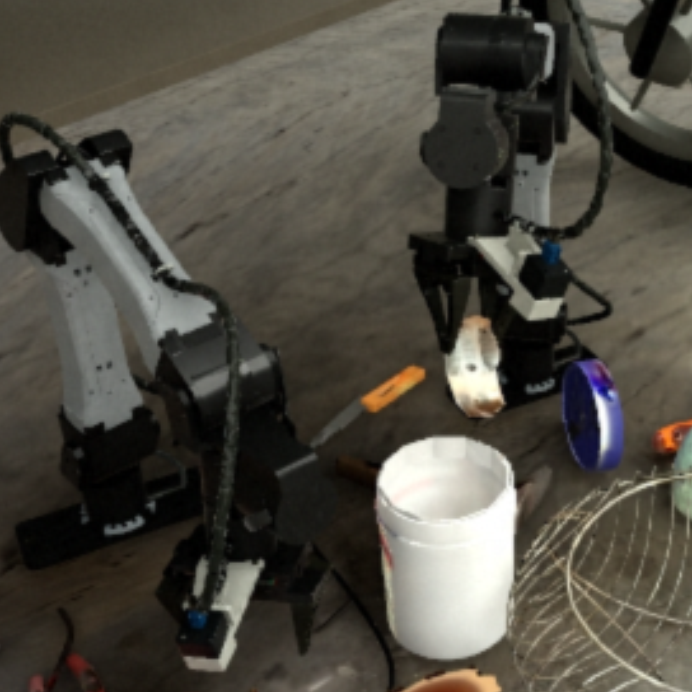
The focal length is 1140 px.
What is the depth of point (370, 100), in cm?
226.9
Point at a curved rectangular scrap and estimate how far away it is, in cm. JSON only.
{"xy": [464, 372], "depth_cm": 98.5}
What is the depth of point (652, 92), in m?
2.305
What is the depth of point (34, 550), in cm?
115.6
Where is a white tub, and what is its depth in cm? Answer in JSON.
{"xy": [471, 573], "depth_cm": 99.7}
